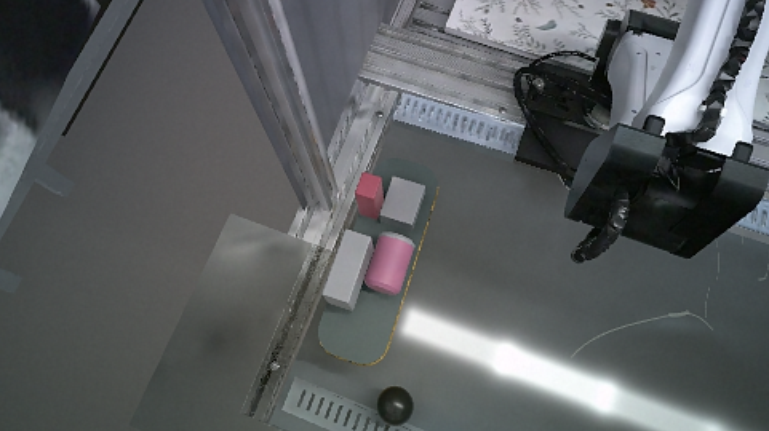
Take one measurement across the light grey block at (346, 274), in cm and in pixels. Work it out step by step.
True size ≈ 8.1 cm
Opposite edges: (336, 306), (361, 233)
Apparent size = √((361 - 336)² + (306 - 233)²) = 77 px
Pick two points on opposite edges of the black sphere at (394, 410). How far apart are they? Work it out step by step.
True size ≈ 3.9 cm
Opposite edges: (394, 386), (394, 426)
Apparent size = 426 - 386 = 40 px
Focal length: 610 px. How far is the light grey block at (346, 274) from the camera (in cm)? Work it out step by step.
Distance = focal length × true size / apparent size = 610 × 8.1 / 77 = 64.2 cm
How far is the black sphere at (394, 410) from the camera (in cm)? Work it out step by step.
Distance = focal length × true size / apparent size = 610 × 3.9 / 40 = 59.5 cm
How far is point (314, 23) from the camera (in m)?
0.57
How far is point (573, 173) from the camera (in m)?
0.71
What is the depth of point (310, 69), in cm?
60.5
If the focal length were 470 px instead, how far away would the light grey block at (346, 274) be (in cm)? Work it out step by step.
Distance = focal length × true size / apparent size = 470 × 8.1 / 77 = 49.4 cm
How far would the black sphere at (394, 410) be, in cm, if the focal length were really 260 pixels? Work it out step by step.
Distance = focal length × true size / apparent size = 260 × 3.9 / 40 = 25.4 cm
